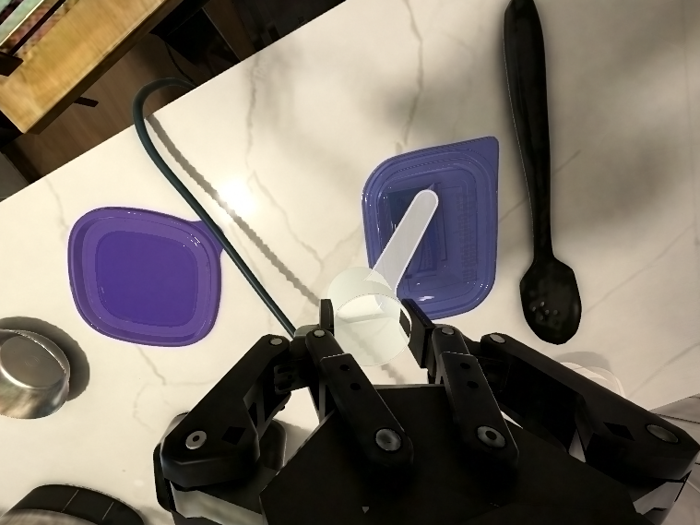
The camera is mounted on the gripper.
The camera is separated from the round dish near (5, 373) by 31.6 cm.
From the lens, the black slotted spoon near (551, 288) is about 37.5 cm away.
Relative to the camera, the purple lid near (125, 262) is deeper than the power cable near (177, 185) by 4.6 cm.
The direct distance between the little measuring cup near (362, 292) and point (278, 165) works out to 20.5 cm.
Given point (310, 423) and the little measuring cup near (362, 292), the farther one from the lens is point (310, 423).
